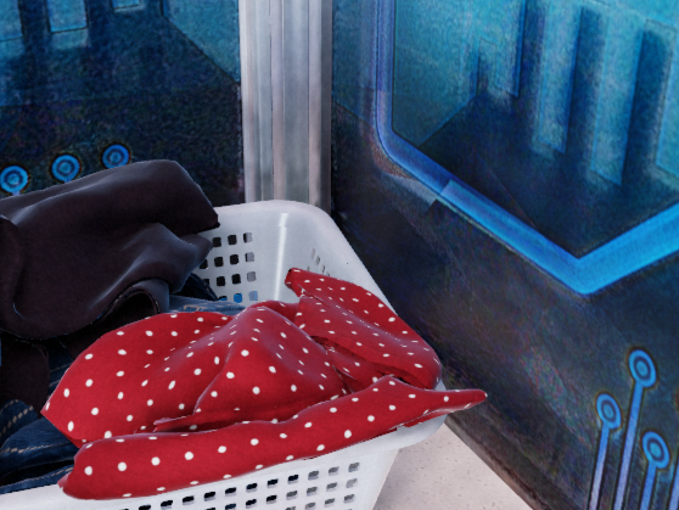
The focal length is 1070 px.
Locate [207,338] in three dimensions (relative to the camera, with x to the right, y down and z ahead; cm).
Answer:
(-6.3, 4.0, 51.5)

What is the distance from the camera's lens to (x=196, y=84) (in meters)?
0.757

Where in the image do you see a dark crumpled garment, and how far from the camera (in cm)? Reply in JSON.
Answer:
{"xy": [13, 264], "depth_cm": 56.7}

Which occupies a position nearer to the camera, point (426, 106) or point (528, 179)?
point (528, 179)

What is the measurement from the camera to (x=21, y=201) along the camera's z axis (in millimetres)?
653

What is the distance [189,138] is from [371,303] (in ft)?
0.810

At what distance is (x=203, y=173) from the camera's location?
792 millimetres

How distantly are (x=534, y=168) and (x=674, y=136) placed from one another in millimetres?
111

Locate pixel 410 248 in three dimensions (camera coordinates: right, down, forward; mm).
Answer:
(49, -4, 747)

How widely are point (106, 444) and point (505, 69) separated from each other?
0.309 meters

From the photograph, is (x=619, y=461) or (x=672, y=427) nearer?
(x=672, y=427)

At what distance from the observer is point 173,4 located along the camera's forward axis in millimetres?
721

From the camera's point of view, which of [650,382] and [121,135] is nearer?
[650,382]

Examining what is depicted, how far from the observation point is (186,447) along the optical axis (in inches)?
17.14

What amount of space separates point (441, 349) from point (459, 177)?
0.135 meters

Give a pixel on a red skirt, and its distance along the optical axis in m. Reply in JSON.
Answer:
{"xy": [259, 380], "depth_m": 0.468}

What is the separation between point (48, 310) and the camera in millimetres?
563

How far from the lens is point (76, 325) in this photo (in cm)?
56.3

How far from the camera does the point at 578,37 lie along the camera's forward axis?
541 millimetres
